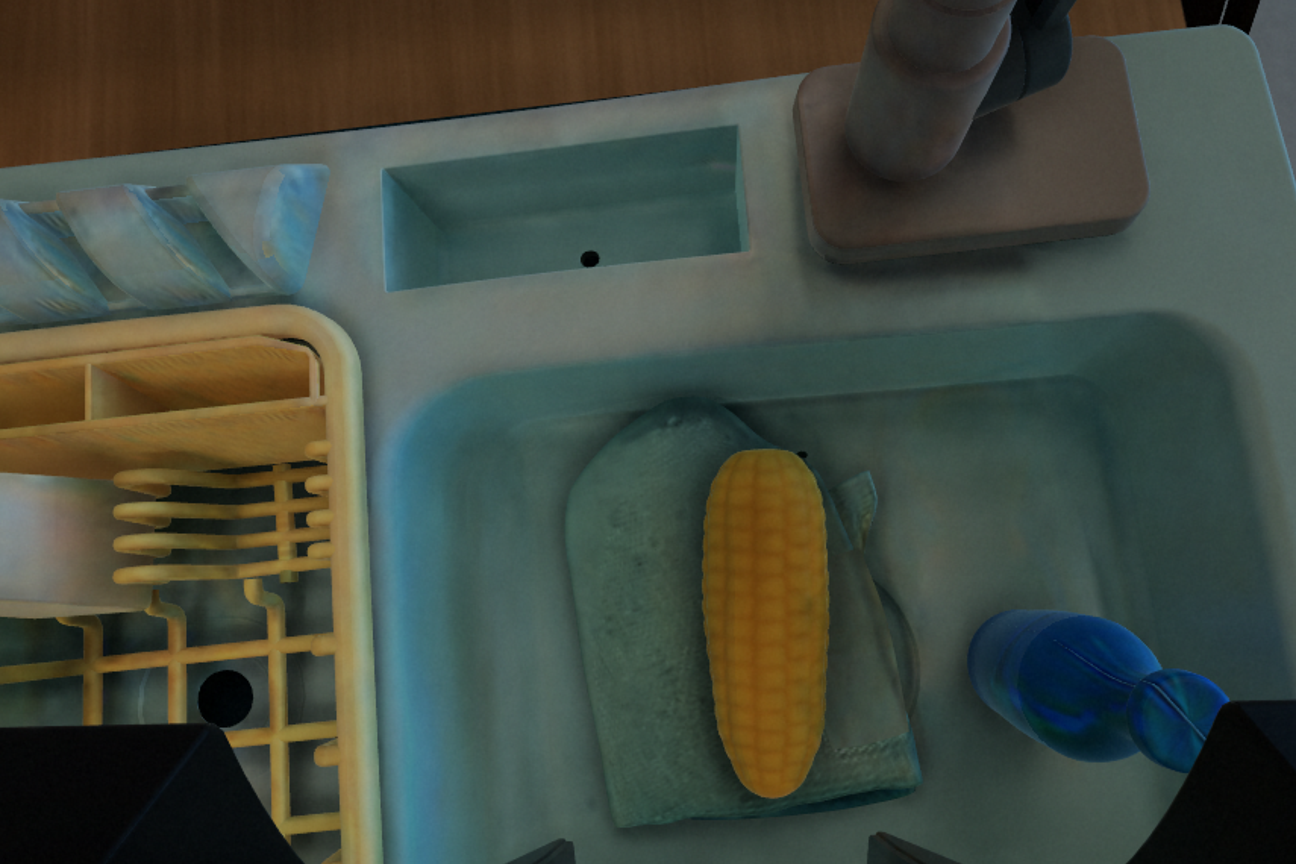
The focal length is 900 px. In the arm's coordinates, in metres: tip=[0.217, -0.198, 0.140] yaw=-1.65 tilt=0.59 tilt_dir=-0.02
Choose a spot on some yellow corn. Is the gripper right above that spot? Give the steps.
Yellow corn: at (788, 576)
Going straight down, the gripper lands at: (731, 760)
Offset right in the picture ≈ 0.015 m
Offset up in the picture ≈ 0.046 m
Picture right, in the arm's axes = (cos(yaw), sin(yaw)) = (cos(-1.65), sin(-1.65)) = (-0.079, -0.997)
Picture up, in the arm's axes = (-sin(yaw), cos(yaw)) = (0.997, -0.079)
Move = offset right * picture right + offset up * picture up = 0.015 * (-0.079, -0.997) + 0.046 * (0.997, -0.079) = (0.045, -0.019) m
Goal = tip + move = (0.217, -0.198) + (0.045, -0.019) = (0.262, -0.217) m
Length of the move = sqrt(0.045^2 + (-0.019)^2) = 0.049 m
Lined up (within 0.02 m)? 0.049 >= 0.02, so no
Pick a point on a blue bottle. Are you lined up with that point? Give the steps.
Blue bottle: at (1081, 705)
Going straight down, the gripper lands at: (731, 760)
Offset right in the picture ≈ 0.075 m
Offset up in the picture ≈ 0.019 m
Picture right, in the arm's axes = (cos(yaw), sin(yaw)) = (cos(-1.65), sin(-1.65)) = (-0.079, -0.997)
Picture up, in the arm's axes = (-sin(yaw), cos(yaw)) = (0.997, -0.079)
Move = offset right * picture right + offset up * picture up = 0.075 * (-0.079, -0.997) + 0.019 * (0.997, -0.079) = (0.013, -0.076) m
Goal = tip + move = (0.217, -0.198) + (0.013, -0.076) = (0.230, -0.274) m
Length of the move = sqrt(0.013^2 + (-0.076)^2) = 0.077 m
Lined up (within 0.02 m)? 0.077 >= 0.02, so no
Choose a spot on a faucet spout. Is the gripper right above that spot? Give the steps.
Faucet spout: at (942, 50)
Going straight down, the gripper lands at: (731, 760)
Offset right in the picture ≈ 0.045 m
Offset up in the picture ≈ 0.142 m
Picture right, in the arm's axes = (cos(yaw), sin(yaw)) = (cos(-1.65), sin(-1.65)) = (-0.079, -0.997)
Picture up, in the arm's axes = (-sin(yaw), cos(yaw)) = (0.997, -0.079)
Move = offset right * picture right + offset up * picture up = 0.045 * (-0.079, -0.997) + 0.142 * (0.997, -0.079) = (0.138, -0.056) m
Goal = tip + move = (0.217, -0.198) + (0.138, -0.056) = (0.355, -0.254) m
Length of the move = sqrt(0.138^2 + (-0.056)^2) = 0.149 m
Lined up (within 0.02 m)? 0.149 >= 0.02, so no
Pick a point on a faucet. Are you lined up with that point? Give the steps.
Faucet: at (1022, 153)
Going straight down, the gripper lands at: (731, 760)
Offset right in the picture ≈ 0.074 m
Offset up in the picture ≈ 0.145 m
Picture right, in the arm's axes = (cos(yaw), sin(yaw)) = (cos(-1.65), sin(-1.65)) = (-0.079, -0.997)
Picture up, in the arm's axes = (-sin(yaw), cos(yaw)) = (0.997, -0.079)
Move = offset right * picture right + offset up * picture up = 0.074 * (-0.079, -0.997) + 0.145 * (0.997, -0.079) = (0.139, -0.085) m
Goal = tip + move = (0.217, -0.198) + (0.139, -0.085) = (0.356, -0.283) m
Length of the move = sqrt(0.139^2 + (-0.085)^2) = 0.163 m
Lined up (within 0.02 m)? 0.163 >= 0.02, so no
